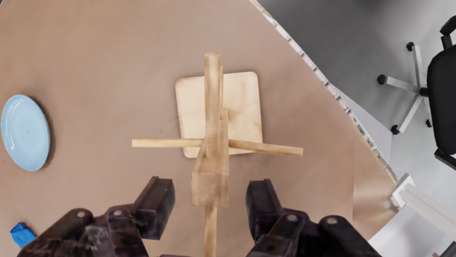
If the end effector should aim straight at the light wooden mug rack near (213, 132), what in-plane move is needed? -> right 2 mm, then up 39 mm
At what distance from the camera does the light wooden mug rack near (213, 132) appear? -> 171 mm
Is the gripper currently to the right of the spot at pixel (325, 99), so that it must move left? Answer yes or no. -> no
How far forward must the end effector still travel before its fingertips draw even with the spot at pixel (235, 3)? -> 326 mm
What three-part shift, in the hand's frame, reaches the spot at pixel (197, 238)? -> left 60 mm, then down 292 mm, then forward 327 mm
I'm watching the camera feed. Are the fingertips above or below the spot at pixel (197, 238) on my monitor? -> above
